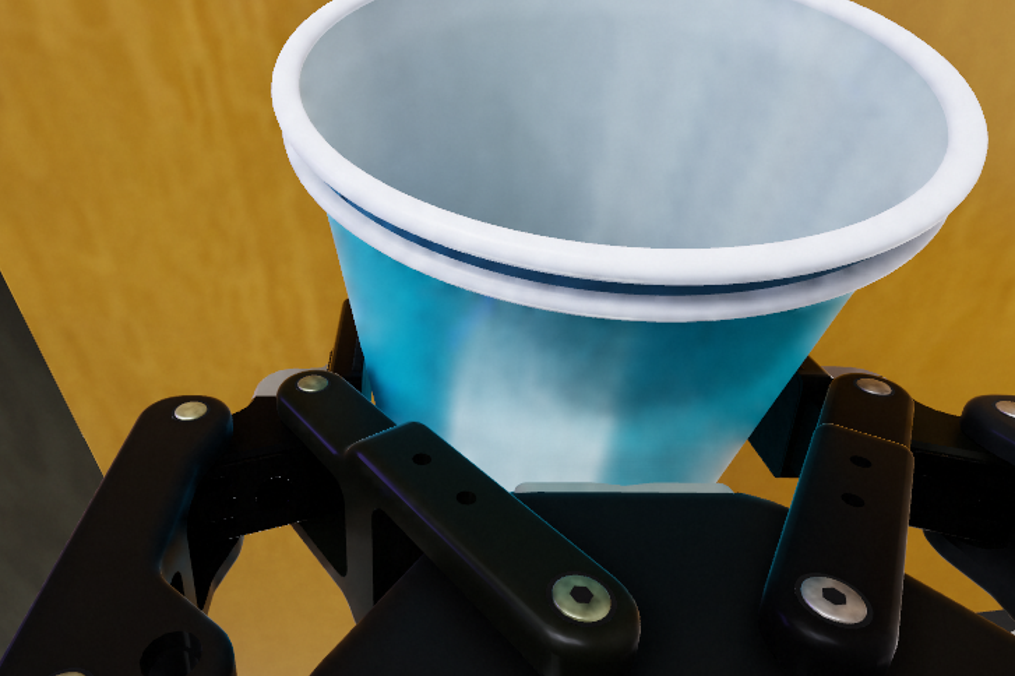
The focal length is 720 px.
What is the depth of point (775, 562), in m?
0.078
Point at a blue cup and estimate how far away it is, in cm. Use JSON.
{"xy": [610, 214], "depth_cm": 17.0}
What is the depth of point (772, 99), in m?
0.133
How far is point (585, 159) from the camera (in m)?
0.164
